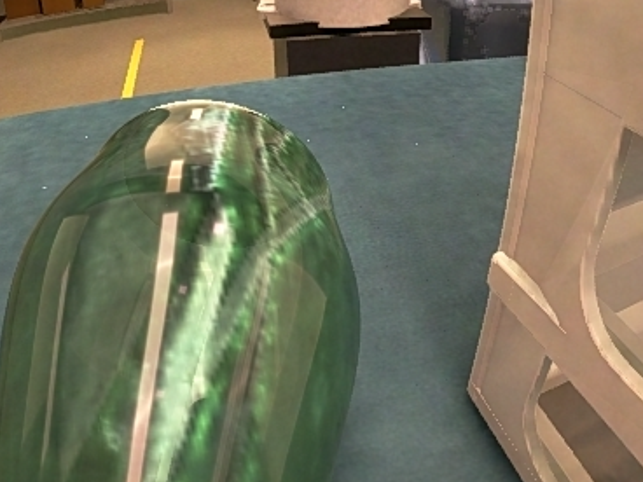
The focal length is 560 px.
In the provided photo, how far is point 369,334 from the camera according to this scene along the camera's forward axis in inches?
8.54

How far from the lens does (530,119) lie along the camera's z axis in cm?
12.2

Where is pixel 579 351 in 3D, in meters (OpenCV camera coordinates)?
(0.061, 0.027, 0.121)

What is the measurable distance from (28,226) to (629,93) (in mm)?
285

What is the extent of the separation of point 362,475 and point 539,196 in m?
0.10

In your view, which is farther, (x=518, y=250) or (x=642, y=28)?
(x=518, y=250)

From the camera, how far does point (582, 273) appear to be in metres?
0.12

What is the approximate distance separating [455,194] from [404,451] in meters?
0.16

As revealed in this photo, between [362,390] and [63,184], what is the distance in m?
0.22

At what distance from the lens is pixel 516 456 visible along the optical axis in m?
0.16

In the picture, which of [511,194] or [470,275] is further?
[470,275]

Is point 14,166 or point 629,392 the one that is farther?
point 14,166

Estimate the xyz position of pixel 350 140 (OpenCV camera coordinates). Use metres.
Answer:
(0.018, -0.063, 0.344)

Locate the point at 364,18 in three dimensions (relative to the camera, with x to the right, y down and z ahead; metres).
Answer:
(0.043, -0.220, 0.518)

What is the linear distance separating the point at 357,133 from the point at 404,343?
0.580 feet

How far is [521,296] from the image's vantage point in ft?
0.46

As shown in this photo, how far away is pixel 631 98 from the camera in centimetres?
9.1

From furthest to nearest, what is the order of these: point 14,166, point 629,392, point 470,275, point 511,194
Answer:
1. point 14,166
2. point 470,275
3. point 511,194
4. point 629,392

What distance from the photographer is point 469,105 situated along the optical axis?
0.39 metres

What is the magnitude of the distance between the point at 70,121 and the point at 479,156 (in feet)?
0.95

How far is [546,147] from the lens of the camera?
121 millimetres

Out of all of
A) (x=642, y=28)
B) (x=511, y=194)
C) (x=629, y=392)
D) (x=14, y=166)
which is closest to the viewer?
(x=642, y=28)

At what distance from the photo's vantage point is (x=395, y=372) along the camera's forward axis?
20.1cm
